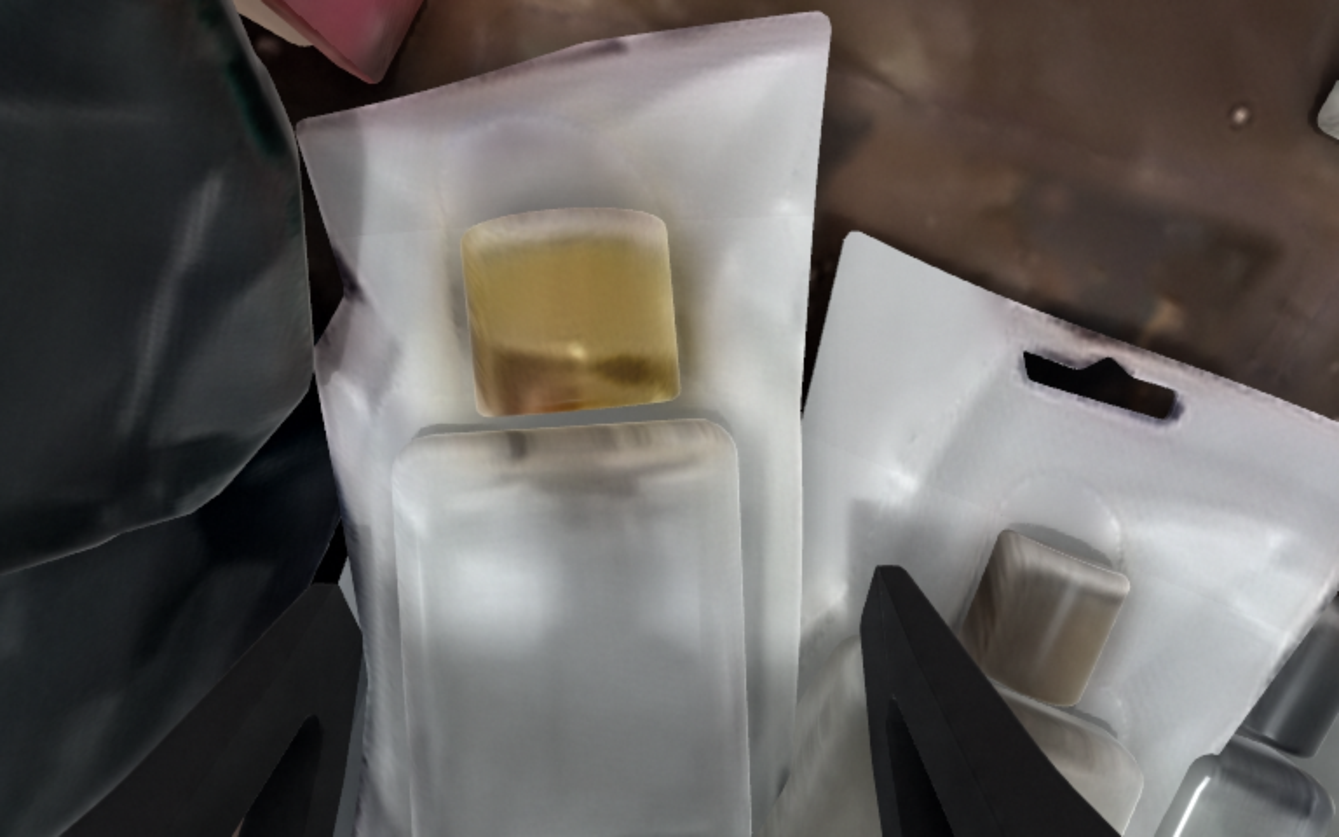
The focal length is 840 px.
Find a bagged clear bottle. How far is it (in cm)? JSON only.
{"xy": [577, 407], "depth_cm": 9.9}
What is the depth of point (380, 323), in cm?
11.7
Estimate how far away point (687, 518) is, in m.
0.106
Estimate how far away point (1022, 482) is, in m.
0.118
